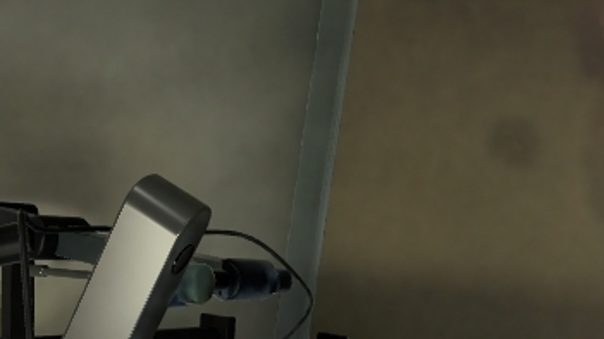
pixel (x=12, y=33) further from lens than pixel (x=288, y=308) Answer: no
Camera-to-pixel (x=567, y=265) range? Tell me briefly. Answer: Depth: 147 cm.
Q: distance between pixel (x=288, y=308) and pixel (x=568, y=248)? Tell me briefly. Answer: About 65 cm apart.
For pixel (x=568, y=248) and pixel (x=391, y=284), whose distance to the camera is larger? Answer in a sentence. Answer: Pixel (x=391, y=284), it's more distant.
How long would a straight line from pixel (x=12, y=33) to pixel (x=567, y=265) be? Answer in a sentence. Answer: I'd say 101 cm.
